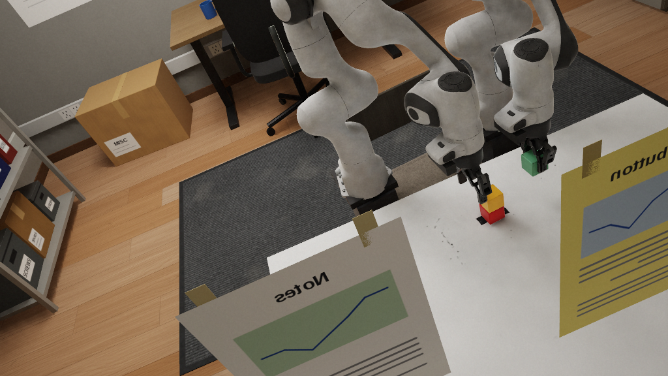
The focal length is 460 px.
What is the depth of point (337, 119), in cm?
130.0
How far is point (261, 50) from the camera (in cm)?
264.4
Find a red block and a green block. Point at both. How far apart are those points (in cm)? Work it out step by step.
Red block: at (490, 220), depth ≈ 124.8 cm
Green block: at (530, 166), depth ≈ 118.3 cm
Difference across the image ≈ 16.5 cm
Depth difference = 124.8 - 118.3 = 6.5 cm
Straight-line distance = sqrt(difference across the image^2 + depth difference^2) = sqrt(16.5^2 + 6.5^2) = 17.7 cm
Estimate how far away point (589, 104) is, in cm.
241.6
